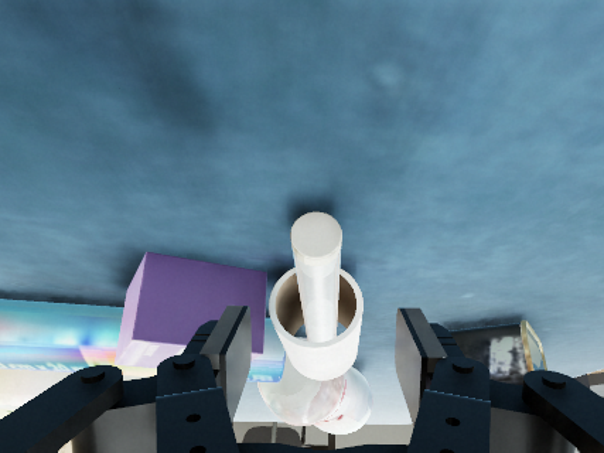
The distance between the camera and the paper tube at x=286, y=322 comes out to 0.297 m.
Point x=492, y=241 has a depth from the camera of 0.230 m.
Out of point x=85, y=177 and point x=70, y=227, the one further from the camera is point x=70, y=227.
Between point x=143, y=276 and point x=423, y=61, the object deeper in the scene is point x=143, y=276.
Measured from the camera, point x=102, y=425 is 0.105 m away.
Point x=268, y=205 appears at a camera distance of 0.205 m.
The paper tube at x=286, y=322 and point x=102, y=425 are 0.195 m apart.
